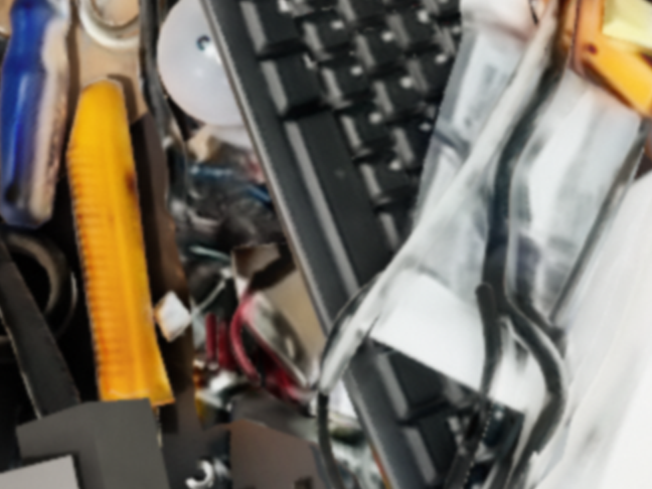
Camera distance of the crumpled whitish packaging near 488,92?
Answer: I'd estimate 23.4 in.
Tell me the distance between the camera and pixel 382,412.
Answer: Approximately 21.8 in.
If you stretched a string from the screwdriver near 42,136 straight to the crumpled whitish packaging near 488,92, how long would it be?
Answer: Looks like 6.4 in.
Please give distance of pixel 106,334 from pixel 460,384.
Answer: 5.0 in or so.
